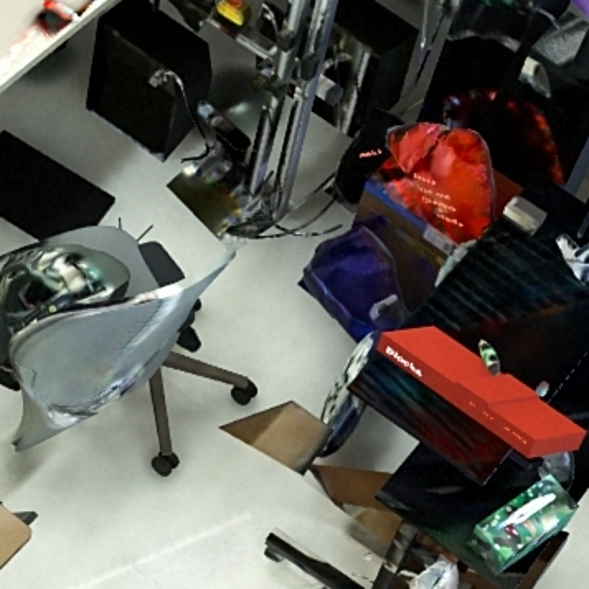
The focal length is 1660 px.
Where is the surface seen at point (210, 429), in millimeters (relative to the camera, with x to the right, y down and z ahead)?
(-233, 374, 4605)

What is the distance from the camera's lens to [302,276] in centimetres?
495.6

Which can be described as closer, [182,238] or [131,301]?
[131,301]

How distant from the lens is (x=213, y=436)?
459.5 centimetres

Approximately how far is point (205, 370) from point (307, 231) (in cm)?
69.4

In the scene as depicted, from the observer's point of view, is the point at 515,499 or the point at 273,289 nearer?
the point at 515,499

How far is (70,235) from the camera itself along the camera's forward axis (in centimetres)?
434.4

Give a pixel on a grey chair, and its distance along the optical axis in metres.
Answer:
[75,347], 3.771 metres

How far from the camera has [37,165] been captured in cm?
499.7

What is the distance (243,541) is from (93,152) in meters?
1.368

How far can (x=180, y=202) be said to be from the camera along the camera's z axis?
16.533 feet

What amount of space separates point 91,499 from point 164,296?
978 millimetres

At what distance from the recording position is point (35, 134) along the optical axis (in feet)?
16.721

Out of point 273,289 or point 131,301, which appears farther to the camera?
point 273,289

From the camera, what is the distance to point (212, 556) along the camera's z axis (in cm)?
438.7

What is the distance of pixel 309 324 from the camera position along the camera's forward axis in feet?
15.948

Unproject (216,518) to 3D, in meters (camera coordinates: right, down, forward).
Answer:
(-0.207, 0.599, 4.453)

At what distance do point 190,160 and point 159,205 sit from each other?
0.677 ft
